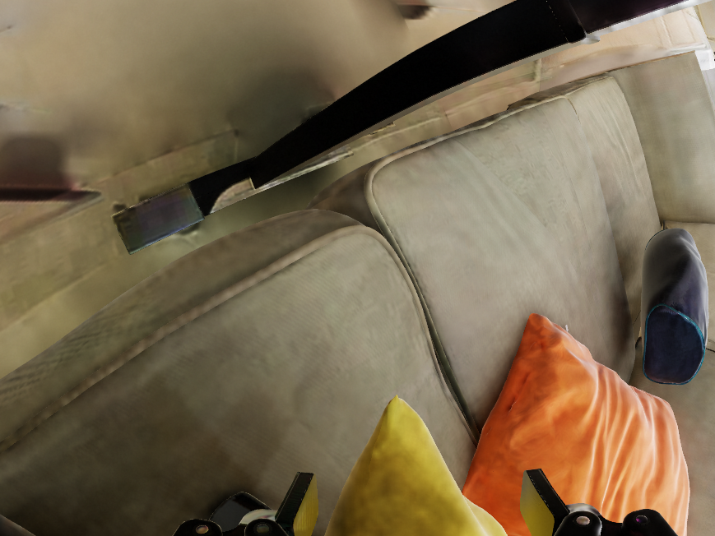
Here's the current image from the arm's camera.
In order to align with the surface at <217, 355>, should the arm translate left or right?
Left.
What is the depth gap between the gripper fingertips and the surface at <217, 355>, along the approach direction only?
79 millimeters.
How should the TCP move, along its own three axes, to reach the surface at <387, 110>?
Left by 20 millimeters / up by 259 millimeters / forward by 249 millimeters.
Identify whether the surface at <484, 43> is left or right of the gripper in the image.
Right.
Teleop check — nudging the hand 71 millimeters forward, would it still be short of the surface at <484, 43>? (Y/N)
Y.
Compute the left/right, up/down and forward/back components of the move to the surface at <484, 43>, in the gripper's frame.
Right by 66 millimeters / up by 285 millimeters / forward by 146 millimeters.
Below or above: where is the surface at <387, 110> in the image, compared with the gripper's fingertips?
Above.
